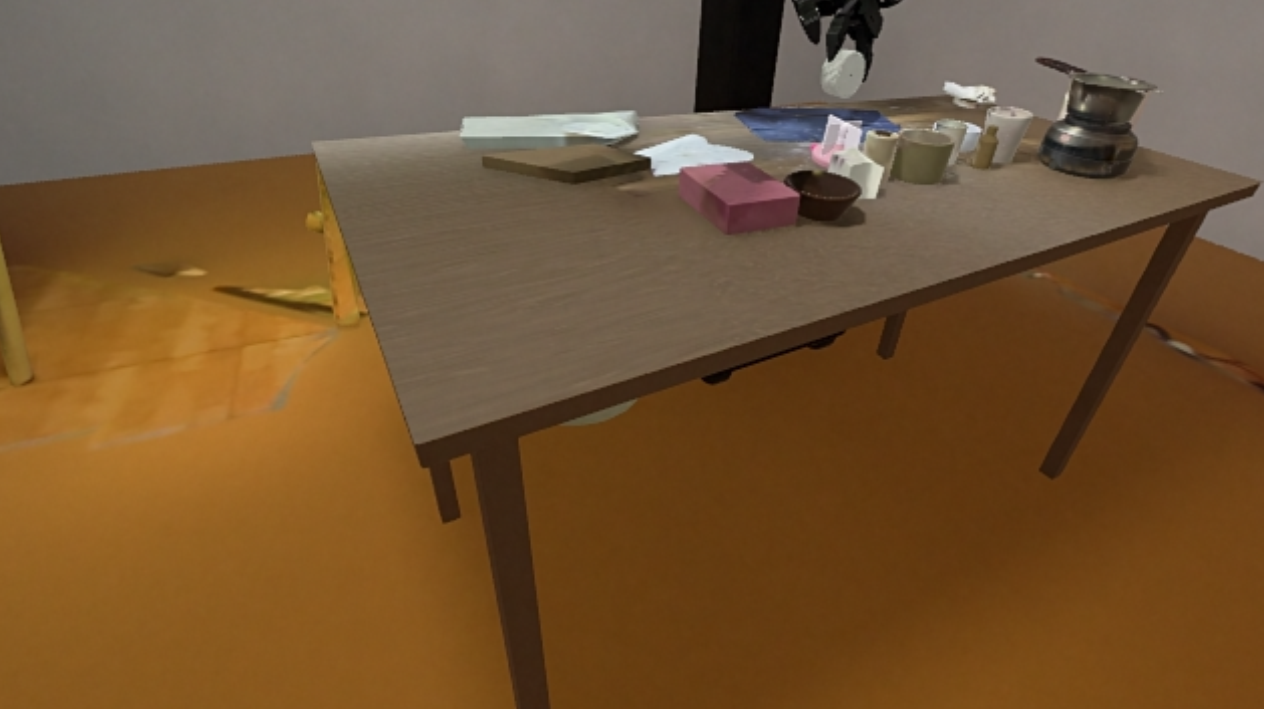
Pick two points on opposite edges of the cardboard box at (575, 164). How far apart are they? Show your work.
Physical size ≈ 27.5 cm
Opposite edges: (482, 164), (650, 164)
Size in pixels = 650 − 482 = 168 px
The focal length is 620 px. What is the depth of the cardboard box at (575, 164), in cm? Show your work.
Distance = focal length × physical size / size in pixels = 620 × 27.5 / 168 = 101.5 cm
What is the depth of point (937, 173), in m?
1.064
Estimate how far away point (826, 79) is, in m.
1.238
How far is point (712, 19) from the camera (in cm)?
163.2
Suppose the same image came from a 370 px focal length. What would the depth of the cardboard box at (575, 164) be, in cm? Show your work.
Distance = focal length × physical size / size in pixels = 370 × 27.5 / 168 = 60.6 cm
